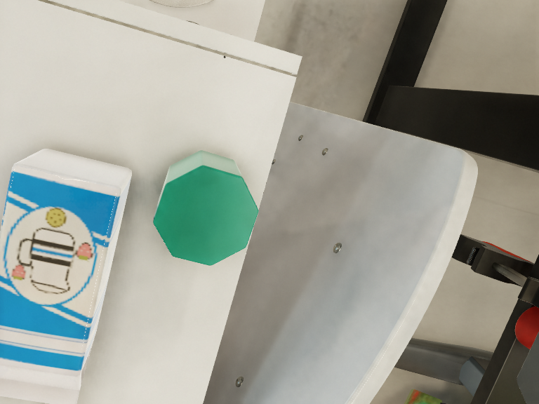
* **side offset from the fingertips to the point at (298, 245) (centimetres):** right: 2.3
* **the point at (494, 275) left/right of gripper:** right
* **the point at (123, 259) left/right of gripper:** left
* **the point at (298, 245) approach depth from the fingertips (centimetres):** 20.2
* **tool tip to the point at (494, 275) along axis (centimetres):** 24.5
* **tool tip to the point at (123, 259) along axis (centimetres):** 10.9
